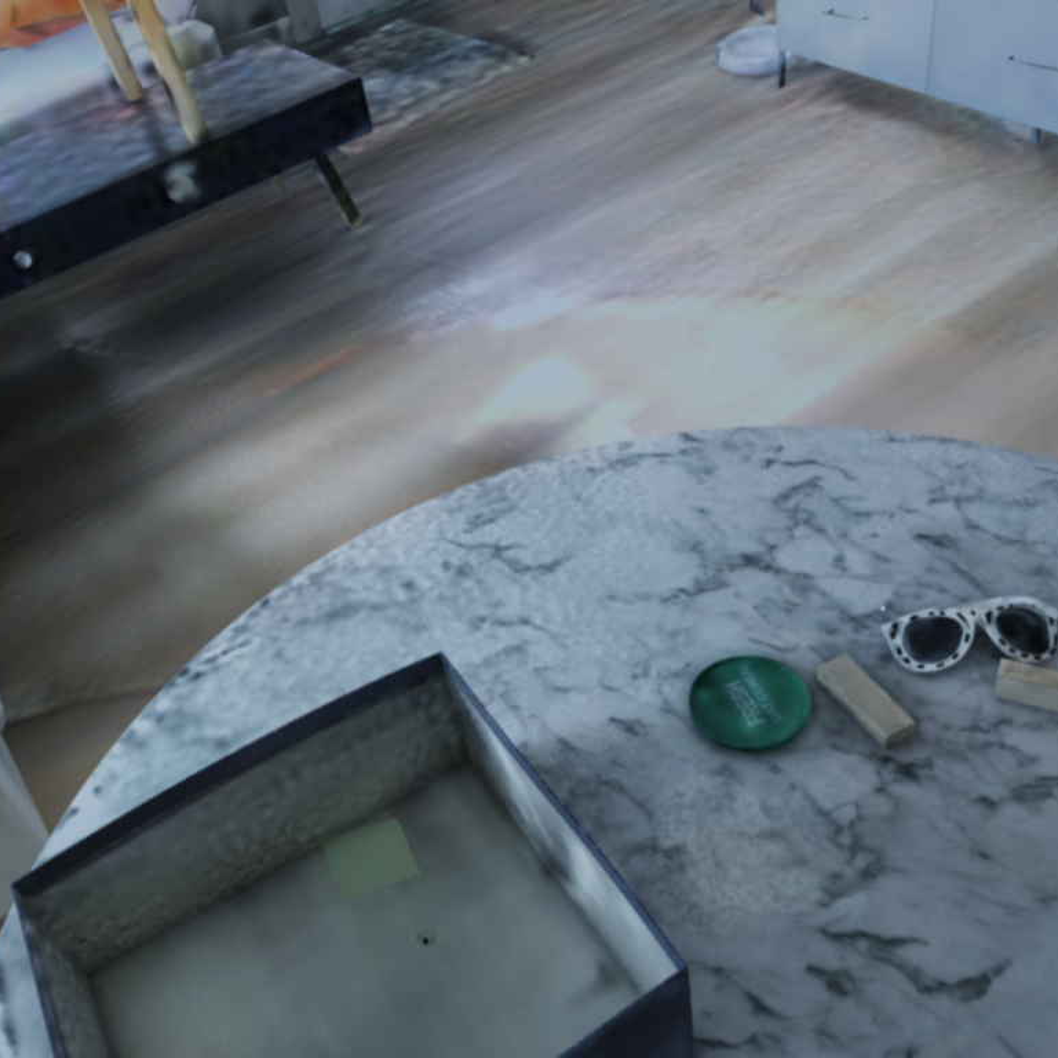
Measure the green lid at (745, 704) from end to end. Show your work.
Actual size ≈ 8.4 cm
Edge pixels: (689, 704), (811, 704)
Size in the image = 811 - 689 = 122 px
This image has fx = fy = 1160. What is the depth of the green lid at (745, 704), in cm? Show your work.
Depth = focal length * actual size / size in the image = 1160 * 8.4 / 122 = 79.9 cm
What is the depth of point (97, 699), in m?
2.00
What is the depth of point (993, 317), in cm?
235.5
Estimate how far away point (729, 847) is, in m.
0.76
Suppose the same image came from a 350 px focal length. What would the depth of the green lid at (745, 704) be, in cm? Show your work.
Depth = focal length * actual size / size in the image = 350 * 8.4 / 122 = 24.1 cm
